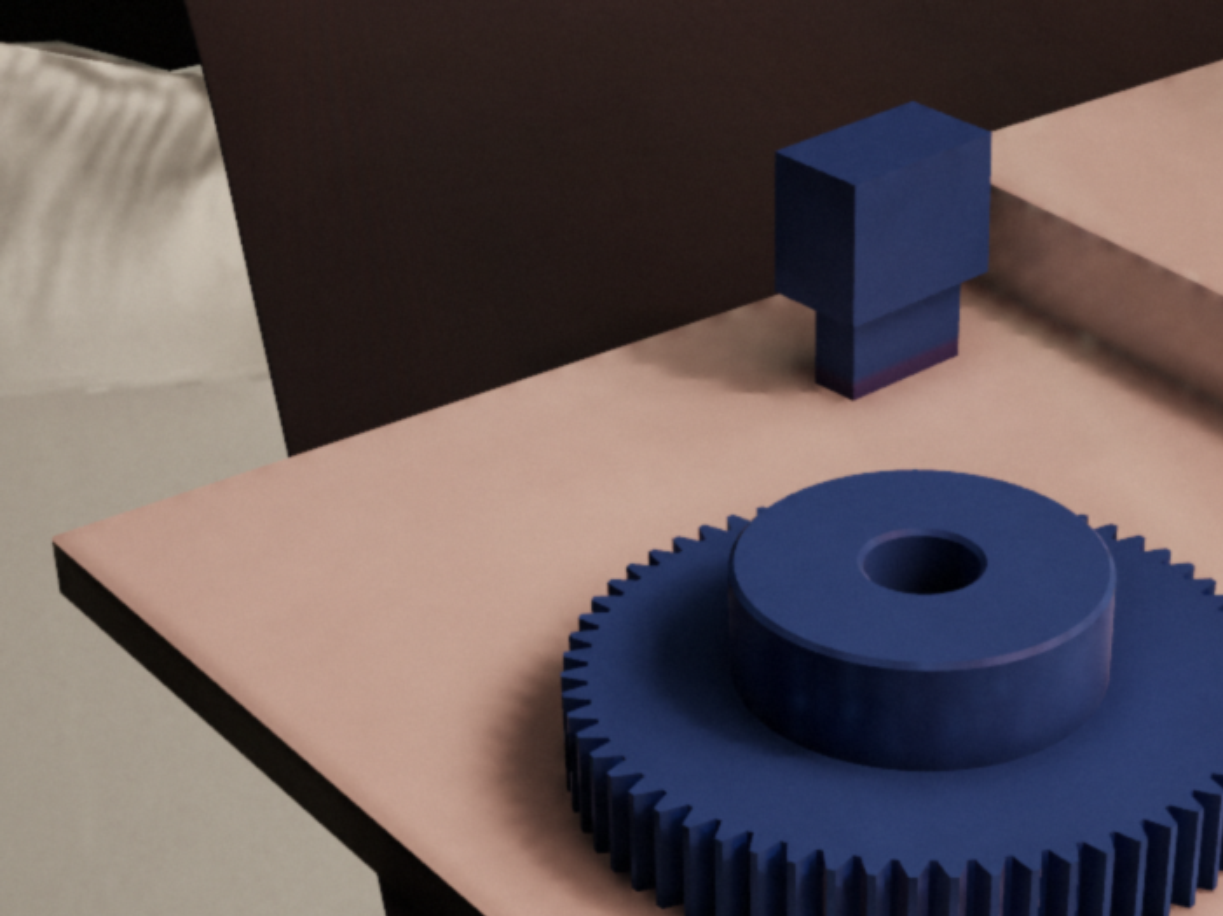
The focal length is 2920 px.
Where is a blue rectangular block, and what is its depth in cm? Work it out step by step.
Position in the image: (892, 246)
Edges: (883, 111), (883, 386)
Size in pixels = 386 - 111 = 275 px
Real size ≈ 3.0 cm
Distance from the camera = focal length × real size / size in pixels = 2920 × 3.0 / 275 = 31.9 cm
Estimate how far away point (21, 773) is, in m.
1.39
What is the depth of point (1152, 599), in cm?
26.5
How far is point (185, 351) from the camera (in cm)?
134.1
